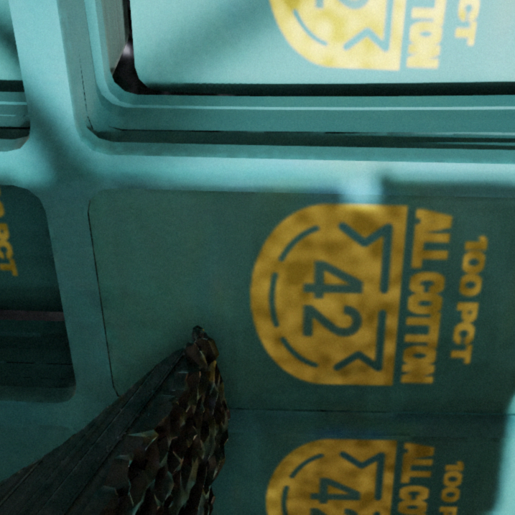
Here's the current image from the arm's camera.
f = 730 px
Q1. For alignment with point (295, 16), what lateral step should the arm take (mm)?
A1. Left by 14 millimeters

Q2. For alignment with point (164, 298), what lateral step should the arm take?
[A] left by 33 millimeters [B] right by 33 millimeters
A2. [A]

Q3. How far is point (295, 16) from me, looking through this camera?
[A] 213 millimeters [B] 67 millimeters [C] 380 millimeters [D] 119 millimeters
A3. [D]

Q4. In the wrist cam view, is point (295, 16) up or down from where the gripper points, and by how much?
[A] up by 40 millimeters [B] down by 40 millimeters
A4. [A]

Q5. Please estimate how far point (164, 298) lies ahead of the gripper tips along its pointing axis. Answer in mm.
A5. 11 millimeters

